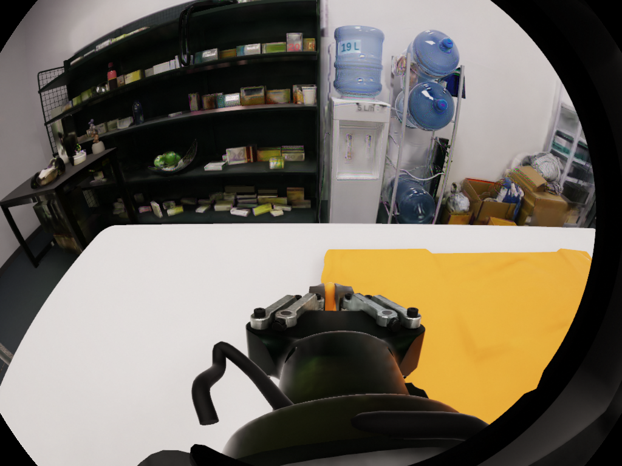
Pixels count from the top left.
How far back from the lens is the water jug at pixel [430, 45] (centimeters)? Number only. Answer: 88.2
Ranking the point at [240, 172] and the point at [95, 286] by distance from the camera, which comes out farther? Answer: point at [240, 172]
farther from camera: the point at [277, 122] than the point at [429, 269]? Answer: yes
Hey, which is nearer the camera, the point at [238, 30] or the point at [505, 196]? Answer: point at [238, 30]
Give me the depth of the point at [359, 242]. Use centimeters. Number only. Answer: 32.7
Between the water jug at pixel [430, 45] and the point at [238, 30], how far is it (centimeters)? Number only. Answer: 117.5
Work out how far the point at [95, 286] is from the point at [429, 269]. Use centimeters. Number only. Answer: 43.6
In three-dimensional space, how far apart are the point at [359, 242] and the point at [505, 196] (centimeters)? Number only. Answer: 172.9
